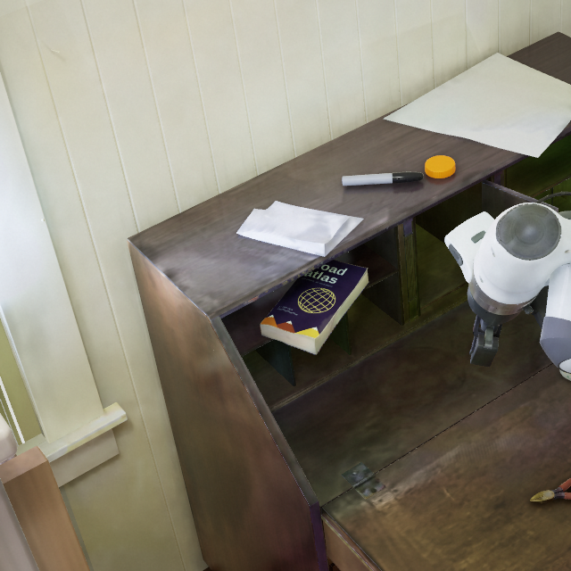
So how far away from us is the book located at (x=301, y=307) in this picture in feet?
6.4 ft
How far apart are the folded white paper located at (x=292, y=219) and the grey marker located at (x=345, y=178) in real space, point to point in feet?
0.4 ft
I need to know which is nearer the camera, the red handled pliers located at (x=551, y=496) or the white paper sheet located at (x=486, y=92).
the red handled pliers
Taking depth into account, what's the distance between the spot at (x=43, y=517) and the white paper sheet located at (x=486, y=92) in feet?
4.6 ft
